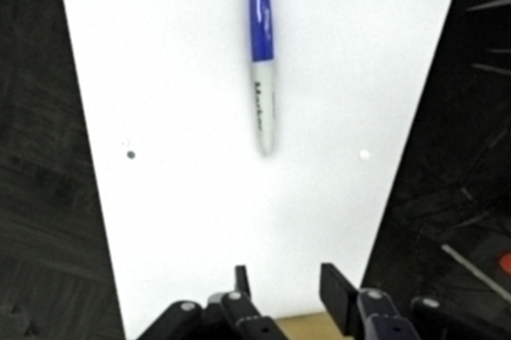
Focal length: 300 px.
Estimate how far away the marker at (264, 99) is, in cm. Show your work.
Real size ≈ 7.8 cm
Opposite edges: (262, 61), (269, 156)
Size in pixels = √((269 - 262)² + (156 - 61)²) = 95 px
Distance from the camera = focal length × real size / size in pixels = 300 × 7.8 / 95 = 24.6 cm
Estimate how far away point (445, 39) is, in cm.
85.4
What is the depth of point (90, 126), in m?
0.258
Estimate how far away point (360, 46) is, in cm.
24.9
